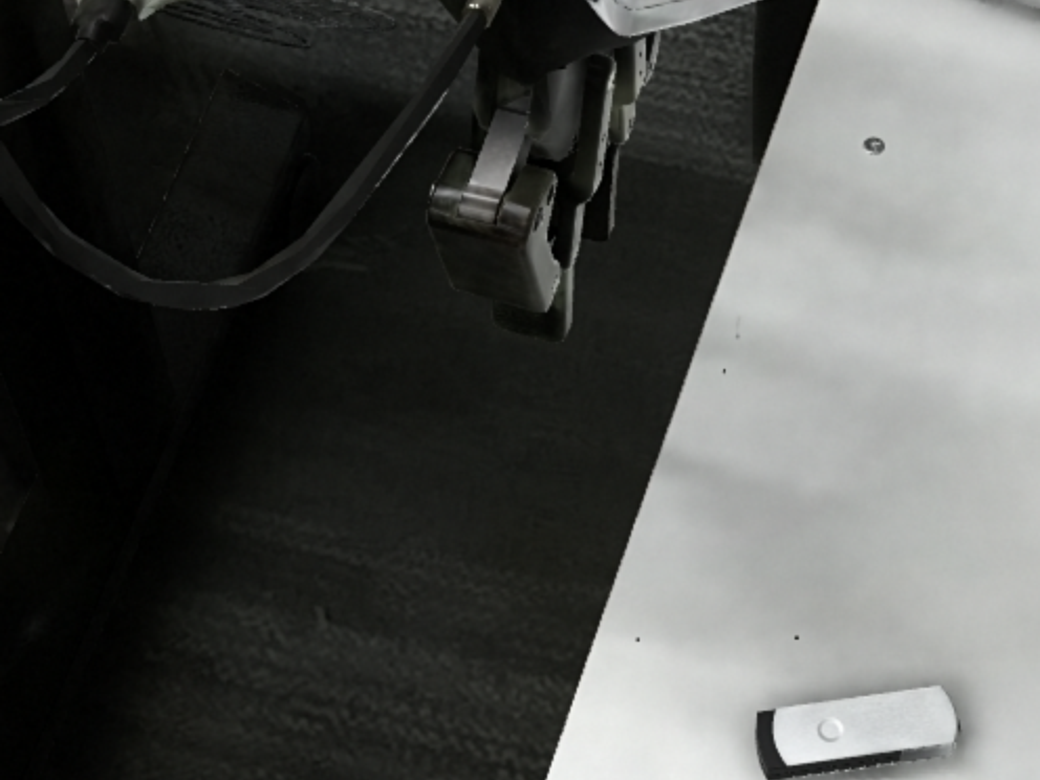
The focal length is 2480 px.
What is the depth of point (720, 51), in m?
1.934
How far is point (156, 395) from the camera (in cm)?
157.9
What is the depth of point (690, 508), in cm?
72.5
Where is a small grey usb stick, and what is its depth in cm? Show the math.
Pixel: (885, 716)
Edges: (756, 747), (957, 719)
Span in the image = sqrt((957 - 756)^2 + (747 - 719)^2) = 203 px
Real span: about 5.5 cm
Depth = focal length * real span / span in the image = 2480 * 5.5 / 203 = 67.2 cm
